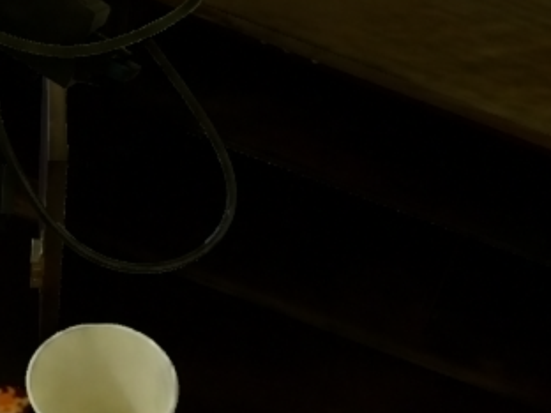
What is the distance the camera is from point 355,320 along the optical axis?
3.484 feet

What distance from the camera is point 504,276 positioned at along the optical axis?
3.640 ft

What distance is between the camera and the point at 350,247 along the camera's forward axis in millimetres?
1103

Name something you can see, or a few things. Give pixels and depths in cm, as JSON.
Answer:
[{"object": "white patterned coffee cup", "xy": [103, 397], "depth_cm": 95.4}]

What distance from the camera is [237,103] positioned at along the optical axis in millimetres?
1001

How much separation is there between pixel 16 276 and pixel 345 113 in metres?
0.26

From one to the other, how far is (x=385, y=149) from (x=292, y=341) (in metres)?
0.16

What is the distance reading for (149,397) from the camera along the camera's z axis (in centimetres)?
92.9

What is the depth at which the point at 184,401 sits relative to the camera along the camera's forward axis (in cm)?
100.4

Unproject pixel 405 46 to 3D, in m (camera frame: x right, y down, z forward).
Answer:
(0.080, -0.098, 0.890)

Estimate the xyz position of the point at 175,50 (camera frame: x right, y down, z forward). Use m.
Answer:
(-0.069, -0.108, 1.023)

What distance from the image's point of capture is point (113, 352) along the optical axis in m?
0.92

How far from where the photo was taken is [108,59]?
0.63m

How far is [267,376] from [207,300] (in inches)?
2.98
